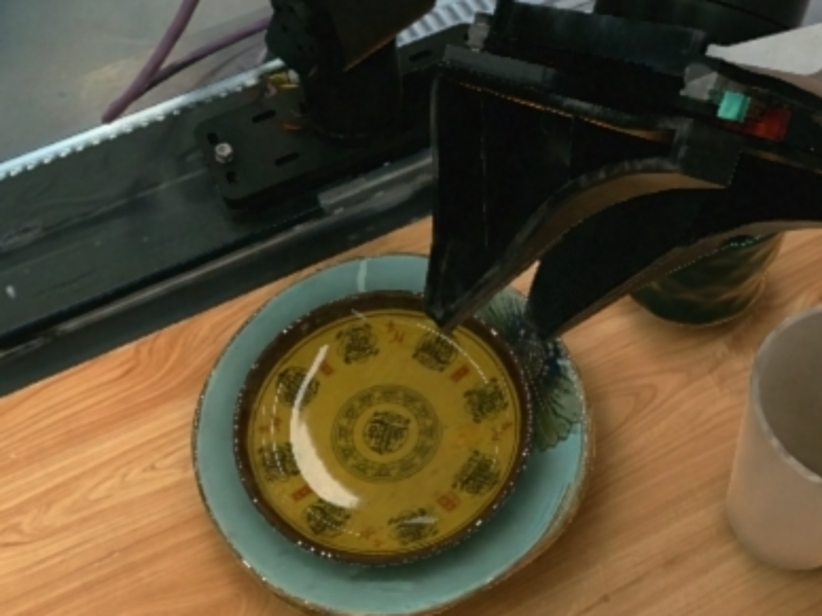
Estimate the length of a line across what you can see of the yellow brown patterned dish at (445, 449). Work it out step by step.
Actual size ≈ 15.1 cm
Edge pixels: (233, 427), (533, 427)
Apparent size = 533 − 233 = 300 px
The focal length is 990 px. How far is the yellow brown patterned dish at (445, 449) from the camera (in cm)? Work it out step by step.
Depth = focal length × actual size ÷ apparent size = 990 × 15.1 ÷ 300 = 49.8 cm
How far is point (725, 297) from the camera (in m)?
0.530
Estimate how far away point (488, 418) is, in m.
0.508
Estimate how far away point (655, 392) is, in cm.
54.1
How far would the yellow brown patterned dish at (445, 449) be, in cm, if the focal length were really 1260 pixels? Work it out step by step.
Depth = focal length × actual size ÷ apparent size = 1260 × 15.1 ÷ 300 = 63.4 cm
